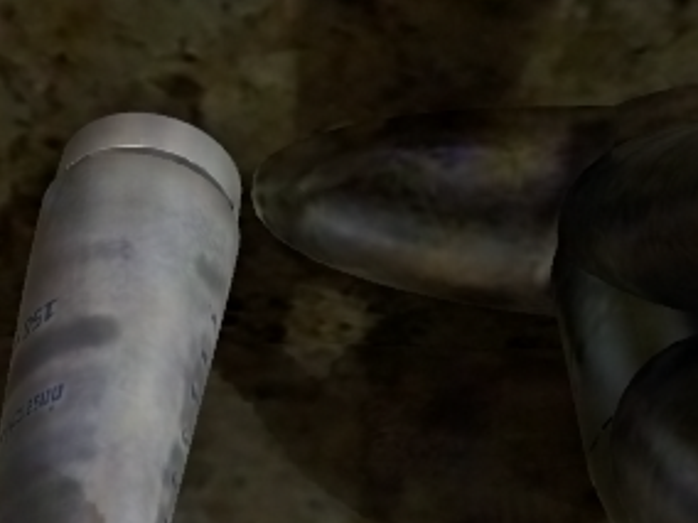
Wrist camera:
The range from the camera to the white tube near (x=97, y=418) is 21.5cm.
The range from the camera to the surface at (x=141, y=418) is 21.7cm.
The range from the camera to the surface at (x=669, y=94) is 25.7cm.
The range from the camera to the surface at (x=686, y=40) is 25.2cm.
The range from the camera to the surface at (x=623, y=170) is 23.7cm.
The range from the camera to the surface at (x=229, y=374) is 31.4cm.
